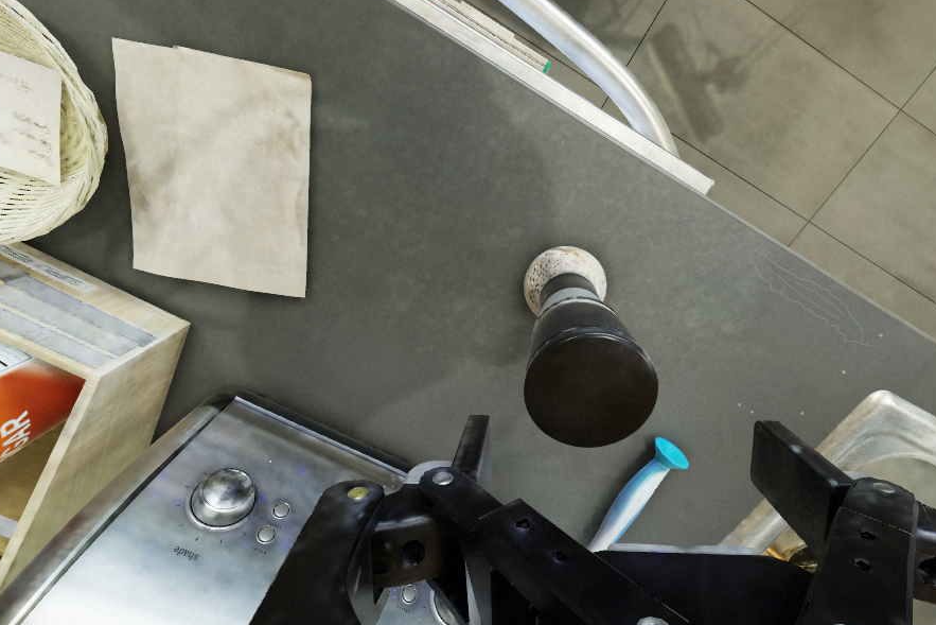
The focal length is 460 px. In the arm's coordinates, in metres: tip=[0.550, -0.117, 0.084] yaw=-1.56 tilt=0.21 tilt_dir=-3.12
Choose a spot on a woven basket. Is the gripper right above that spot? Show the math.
Woven basket: pixel (85, 122)
Spot straight below the gripper: (597, 377)
Offset right in the picture ≈ -0.285 m
Offset up in the picture ≈ 0.103 m
Picture right, in the arm's axes = (cos(yaw), sin(yaw)) = (cos(-1.56), sin(-1.56)) = (0.011, -1.000)
Picture up, in the arm's axes = (-sin(yaw), cos(yaw)) = (1.000, 0.011)
Move = offset right · picture right + offset up · picture up = -0.285 · (0.011, -1.000) + 0.103 · (1.000, 0.011) = (0.100, 0.286) m
New position = tip + move = (0.550, -0.117) + (0.100, 0.286) = (0.650, 0.169) m
Length of the move = √(0.100² + 0.286²) = 0.303 m
Lined up (within 0.02 m)? 0.303 ≥ 0.02, so no
